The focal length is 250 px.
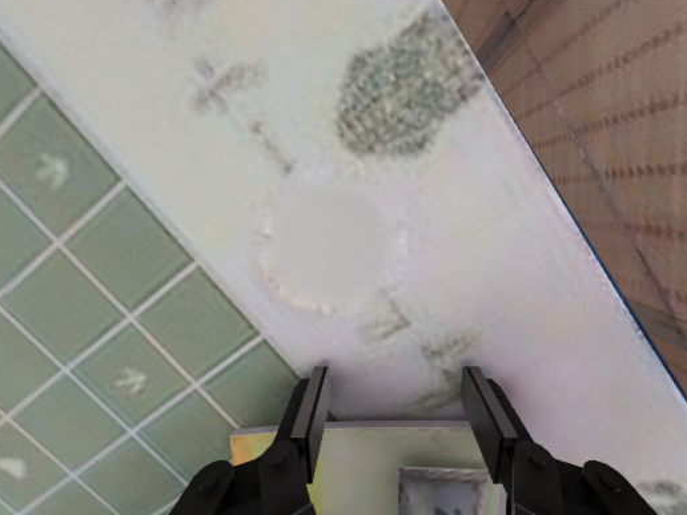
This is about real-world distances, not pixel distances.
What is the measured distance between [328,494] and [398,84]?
0.215m

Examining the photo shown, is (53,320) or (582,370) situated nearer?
(582,370)

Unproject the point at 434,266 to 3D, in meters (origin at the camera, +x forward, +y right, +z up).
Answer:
(0.116, 0.047, -0.003)

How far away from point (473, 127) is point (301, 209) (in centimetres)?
8.6

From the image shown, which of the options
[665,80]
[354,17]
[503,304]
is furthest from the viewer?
[665,80]

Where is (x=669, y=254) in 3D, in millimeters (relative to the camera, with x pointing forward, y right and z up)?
(219, 356, 5)

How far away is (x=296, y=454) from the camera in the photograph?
9.1cm

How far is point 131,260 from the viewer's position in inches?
5.46

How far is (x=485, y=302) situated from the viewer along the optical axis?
0.117 metres

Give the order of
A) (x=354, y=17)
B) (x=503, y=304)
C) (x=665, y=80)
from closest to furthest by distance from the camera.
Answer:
(x=354, y=17)
(x=503, y=304)
(x=665, y=80)

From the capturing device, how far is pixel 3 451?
18.2 centimetres

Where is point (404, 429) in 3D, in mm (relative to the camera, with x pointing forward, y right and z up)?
(136, 35, -89)

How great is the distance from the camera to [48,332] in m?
0.157

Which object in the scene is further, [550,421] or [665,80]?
[665,80]

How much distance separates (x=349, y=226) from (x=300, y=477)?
89mm

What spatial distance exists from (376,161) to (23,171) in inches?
6.42

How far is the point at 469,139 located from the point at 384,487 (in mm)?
188

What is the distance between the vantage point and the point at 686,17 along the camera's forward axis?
17.1 centimetres

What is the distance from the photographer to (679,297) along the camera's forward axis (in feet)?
0.707

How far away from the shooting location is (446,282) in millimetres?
117

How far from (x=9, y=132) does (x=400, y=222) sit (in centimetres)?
18.1

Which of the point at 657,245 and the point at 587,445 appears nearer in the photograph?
the point at 587,445

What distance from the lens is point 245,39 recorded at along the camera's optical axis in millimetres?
104
